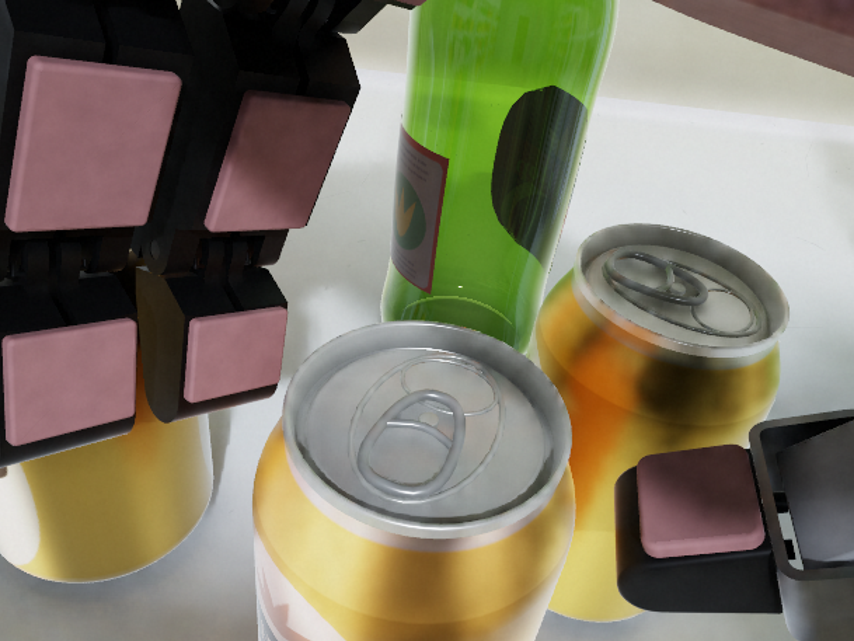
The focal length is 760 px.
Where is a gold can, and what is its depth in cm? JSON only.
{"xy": [419, 533], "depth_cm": 12.2}
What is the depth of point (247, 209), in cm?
14.8
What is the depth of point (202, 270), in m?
0.161
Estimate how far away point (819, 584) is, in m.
0.119
